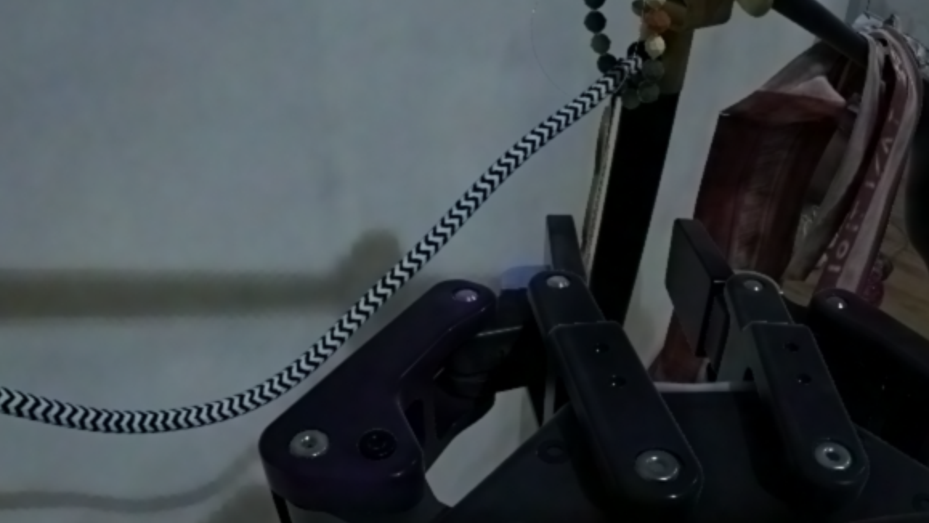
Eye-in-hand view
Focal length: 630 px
Q: The red striped cloth @ 756,137 is to the right of the end effector, true? Return a boolean.
A: True
Q: How far should I advance the hand so its fingertips are level with the spot at pixel 95,284 in centimetres?
A: 6.6 cm
Q: Forward distance along the gripper's pointing direction, fingertips to the red striped cloth @ 756,137 in centimetres?
A: 22.4 cm
Q: The gripper should point straight at the spot at pixel 132,275. How far must it move in each in-plane direction in centimetres?
A: Left 21.5 cm; down 5.6 cm
Q: Which side of the fingers is the spot at pixel 95,284 on, and how far over in centimetres?
A: Left 22.6 cm
Q: How far forward, along the gripper's axis, is the spot at pixel 132,275 from the tips of the jaws in centimetres?
A: 8.4 cm
Q: What's the vertical misalignment between the gripper heading and the spot at pixel 95,284, seen in the wrist cam in centimetres?
A: Down 5.2 cm
